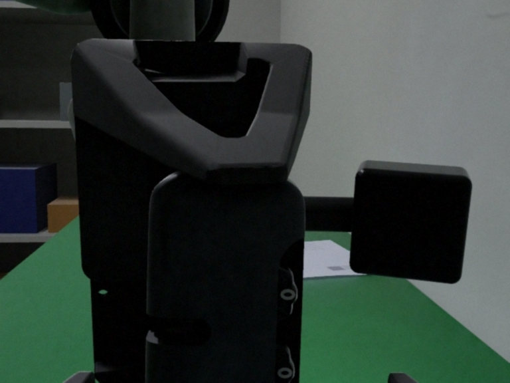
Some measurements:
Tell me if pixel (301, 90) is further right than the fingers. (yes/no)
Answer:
Yes.
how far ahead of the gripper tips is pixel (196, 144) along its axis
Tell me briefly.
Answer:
Approximately 23mm.
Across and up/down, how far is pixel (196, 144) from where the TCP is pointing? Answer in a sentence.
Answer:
You'd go 9mm to the left and 42mm up.
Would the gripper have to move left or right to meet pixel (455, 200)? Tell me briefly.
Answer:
Should be right.
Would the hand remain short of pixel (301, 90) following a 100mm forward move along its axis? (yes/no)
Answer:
No.
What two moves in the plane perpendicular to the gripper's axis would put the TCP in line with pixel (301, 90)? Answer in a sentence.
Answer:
The gripper should go 15mm to the right and 43mm up.
